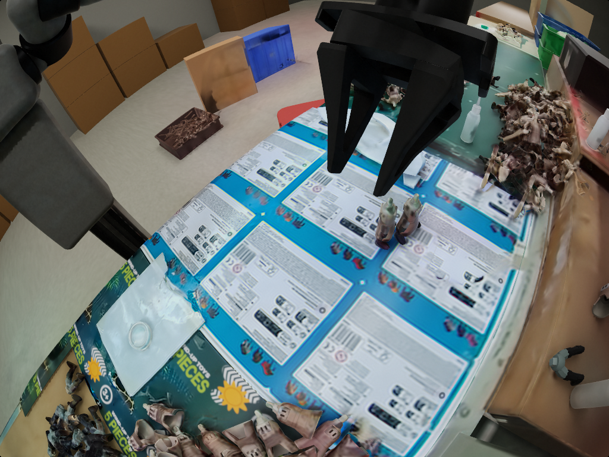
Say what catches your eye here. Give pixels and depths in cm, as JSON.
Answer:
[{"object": "pale flat sheet", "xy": [166, 321], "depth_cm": 25.4}, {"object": "printed sheet", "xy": [68, 344], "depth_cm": 24.3}]

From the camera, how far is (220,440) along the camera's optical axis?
0.571 feet

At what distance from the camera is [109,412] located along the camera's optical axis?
0.642 feet

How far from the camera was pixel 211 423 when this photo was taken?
19.3cm

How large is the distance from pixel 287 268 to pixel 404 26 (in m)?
0.239

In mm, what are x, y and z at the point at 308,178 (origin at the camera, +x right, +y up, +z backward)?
(6, 66, -342)

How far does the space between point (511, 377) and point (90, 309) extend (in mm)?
517

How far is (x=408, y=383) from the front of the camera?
0.642ft

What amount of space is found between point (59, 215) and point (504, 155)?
0.766 meters

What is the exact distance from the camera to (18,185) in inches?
10.06

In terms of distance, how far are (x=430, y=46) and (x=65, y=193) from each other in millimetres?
570

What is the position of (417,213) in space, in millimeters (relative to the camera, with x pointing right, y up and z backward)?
(110, 14, -238)

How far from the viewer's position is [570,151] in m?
0.237

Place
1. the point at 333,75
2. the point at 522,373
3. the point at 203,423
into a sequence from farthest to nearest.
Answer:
the point at 203,423 → the point at 522,373 → the point at 333,75

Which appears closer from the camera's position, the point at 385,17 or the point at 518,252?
the point at 385,17

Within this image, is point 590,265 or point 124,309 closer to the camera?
point 590,265

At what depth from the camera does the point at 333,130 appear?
14.2cm

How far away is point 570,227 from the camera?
0.626 feet
